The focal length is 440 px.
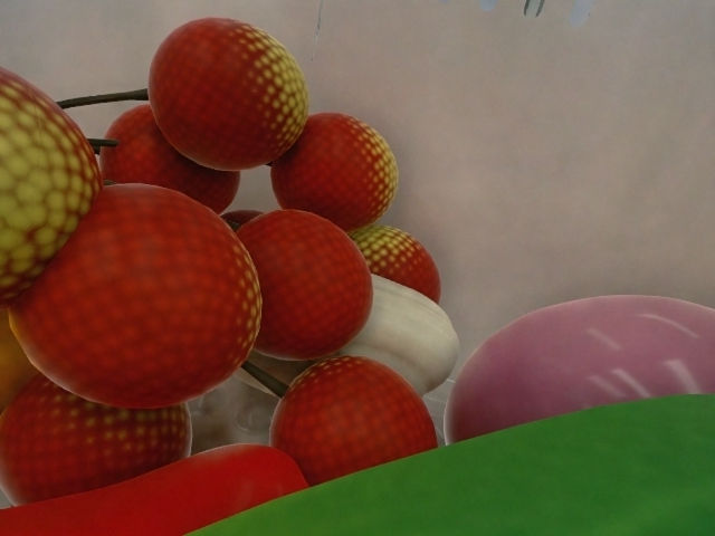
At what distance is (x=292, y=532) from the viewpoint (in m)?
0.038

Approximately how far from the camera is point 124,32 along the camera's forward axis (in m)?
0.159

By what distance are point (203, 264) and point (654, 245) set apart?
128 mm

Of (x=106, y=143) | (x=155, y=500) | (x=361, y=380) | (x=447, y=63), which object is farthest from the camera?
(x=447, y=63)

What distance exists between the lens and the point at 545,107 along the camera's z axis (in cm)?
13.4

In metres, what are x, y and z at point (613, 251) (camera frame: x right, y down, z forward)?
(0.079, -0.005, 0.137)

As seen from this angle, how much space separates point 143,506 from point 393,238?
0.091 meters

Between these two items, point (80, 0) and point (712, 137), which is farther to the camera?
point (80, 0)

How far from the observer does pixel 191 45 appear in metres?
0.099

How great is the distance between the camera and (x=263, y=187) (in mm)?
164

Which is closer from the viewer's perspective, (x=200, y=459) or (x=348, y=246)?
(x=200, y=459)

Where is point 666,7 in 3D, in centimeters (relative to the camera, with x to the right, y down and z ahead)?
(8.3, -7.0, 11.9)

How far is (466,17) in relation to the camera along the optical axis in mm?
133

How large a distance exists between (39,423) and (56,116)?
57 mm

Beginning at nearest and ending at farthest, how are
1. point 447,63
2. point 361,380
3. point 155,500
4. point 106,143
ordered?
point 155,500
point 361,380
point 106,143
point 447,63

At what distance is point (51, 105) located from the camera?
0.208ft

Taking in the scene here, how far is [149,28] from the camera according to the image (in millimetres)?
156

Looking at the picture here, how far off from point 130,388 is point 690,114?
0.150 metres

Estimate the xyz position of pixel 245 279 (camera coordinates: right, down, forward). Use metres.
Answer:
(-0.018, 0.002, 0.072)

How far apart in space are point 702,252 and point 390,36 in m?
0.111

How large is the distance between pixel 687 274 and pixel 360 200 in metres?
0.095

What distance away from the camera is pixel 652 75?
0.124 m
